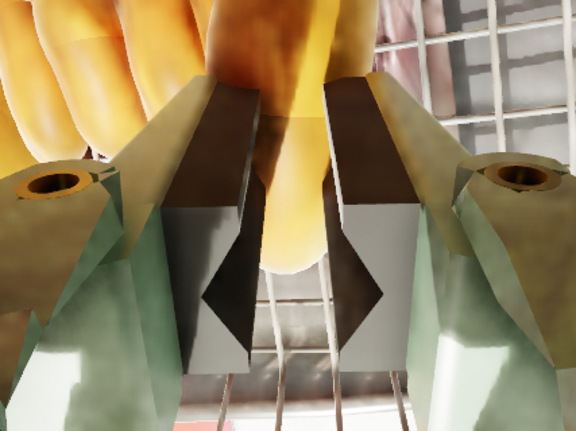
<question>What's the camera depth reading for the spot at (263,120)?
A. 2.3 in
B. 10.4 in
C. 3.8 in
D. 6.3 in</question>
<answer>C. 3.8 in</answer>
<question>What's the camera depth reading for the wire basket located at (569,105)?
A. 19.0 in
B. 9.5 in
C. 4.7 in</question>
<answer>B. 9.5 in</answer>
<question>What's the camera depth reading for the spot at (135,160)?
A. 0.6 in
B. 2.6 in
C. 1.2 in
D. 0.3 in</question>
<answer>B. 2.6 in</answer>
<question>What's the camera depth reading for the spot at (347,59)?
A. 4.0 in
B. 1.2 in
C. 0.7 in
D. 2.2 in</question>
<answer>A. 4.0 in</answer>
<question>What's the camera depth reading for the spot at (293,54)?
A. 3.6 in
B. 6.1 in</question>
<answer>A. 3.6 in</answer>
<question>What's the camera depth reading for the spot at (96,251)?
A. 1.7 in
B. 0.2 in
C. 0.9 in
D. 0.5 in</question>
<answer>A. 1.7 in</answer>
